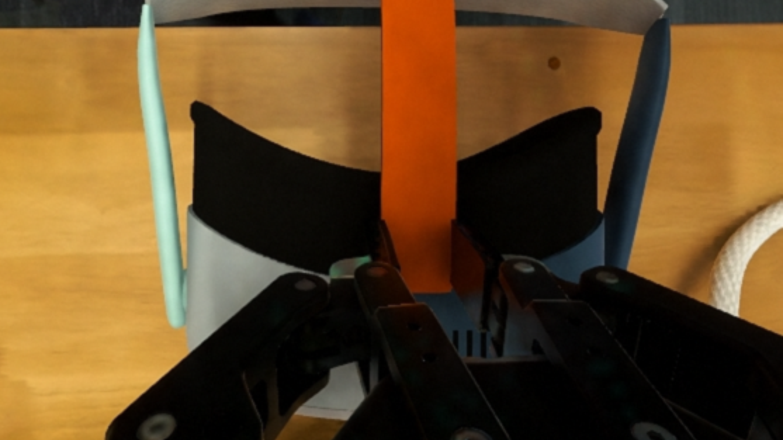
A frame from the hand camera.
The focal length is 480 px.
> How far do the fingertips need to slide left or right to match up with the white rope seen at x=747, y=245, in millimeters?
Right: 243 mm
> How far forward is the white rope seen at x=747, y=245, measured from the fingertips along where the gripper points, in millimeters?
119 mm
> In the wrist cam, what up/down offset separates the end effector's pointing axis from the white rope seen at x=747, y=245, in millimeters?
Down: 62 mm
